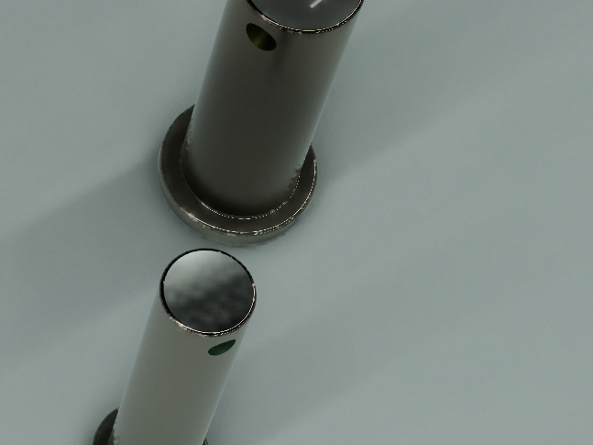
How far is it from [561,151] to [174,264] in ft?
0.379

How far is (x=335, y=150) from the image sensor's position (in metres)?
0.566

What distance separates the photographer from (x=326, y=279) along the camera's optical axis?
555 mm

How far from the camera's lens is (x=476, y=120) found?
573 mm

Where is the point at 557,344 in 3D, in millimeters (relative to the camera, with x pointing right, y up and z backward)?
(44, -20, -557)

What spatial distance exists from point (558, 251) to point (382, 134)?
0.036 metres

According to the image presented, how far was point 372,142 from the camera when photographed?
56.8cm

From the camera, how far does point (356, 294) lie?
0.554 m

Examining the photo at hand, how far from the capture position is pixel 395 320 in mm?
553

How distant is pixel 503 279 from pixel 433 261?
12 mm

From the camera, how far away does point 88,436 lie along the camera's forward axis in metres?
0.535

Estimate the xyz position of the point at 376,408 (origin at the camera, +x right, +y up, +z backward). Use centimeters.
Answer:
(1.3, -3.1, -54.6)

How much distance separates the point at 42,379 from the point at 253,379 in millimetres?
35

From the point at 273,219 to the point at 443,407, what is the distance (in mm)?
42

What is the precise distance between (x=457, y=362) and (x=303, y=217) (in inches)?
1.41

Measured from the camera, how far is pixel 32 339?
540mm

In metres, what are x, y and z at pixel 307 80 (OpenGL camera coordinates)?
(0.002, 0.022, -0.512)

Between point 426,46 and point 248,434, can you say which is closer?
point 248,434

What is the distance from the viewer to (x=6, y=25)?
566mm
